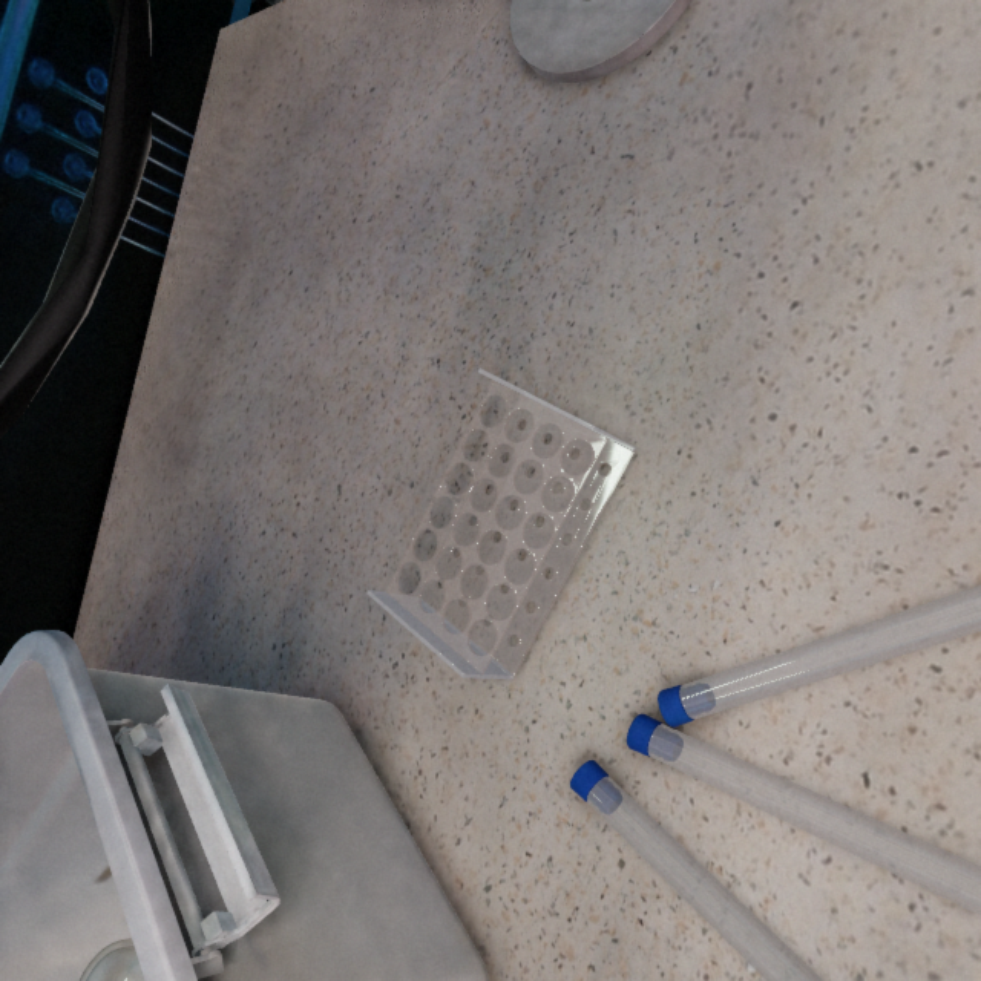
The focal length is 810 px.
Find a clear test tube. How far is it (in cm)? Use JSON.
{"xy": [898, 853], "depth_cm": 27.9}
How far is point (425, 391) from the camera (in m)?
0.482
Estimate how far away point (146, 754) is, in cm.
32.6
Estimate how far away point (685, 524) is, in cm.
36.6
